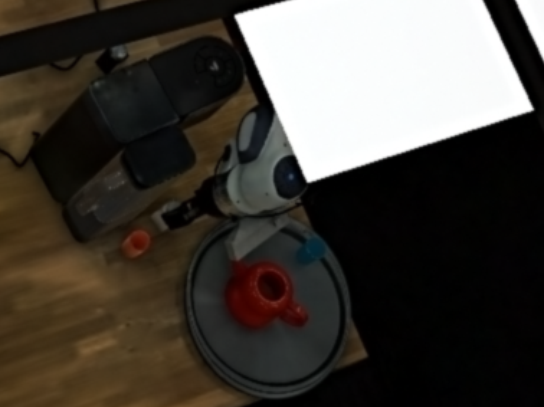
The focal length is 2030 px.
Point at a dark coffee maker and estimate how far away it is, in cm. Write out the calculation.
Pixel: (89, 141)
Edge pixels: (36, 167), (235, 49)
Span in pixels = sqrt((235 - 36)^2 + (167 - 49)^2) = 231 px
Actual span: about 41.4 cm
Depth = focal length * actual span / span in pixels = 2030 * 41.4 / 231 = 363.8 cm
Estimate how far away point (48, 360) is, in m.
3.450
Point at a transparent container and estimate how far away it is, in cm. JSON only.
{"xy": [120, 206], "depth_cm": 338.6}
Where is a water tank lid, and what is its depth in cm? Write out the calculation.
Pixel: (156, 168)
Edge pixels: (148, 136), (169, 179)
Span in pixels = sqrt((169 - 148)^2 + (179 - 136)^2) = 48 px
Actual span: about 7.9 cm
Depth = focal length * actual span / span in pixels = 2030 * 7.9 / 48 = 334.1 cm
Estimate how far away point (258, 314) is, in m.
3.574
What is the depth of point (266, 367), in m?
3.613
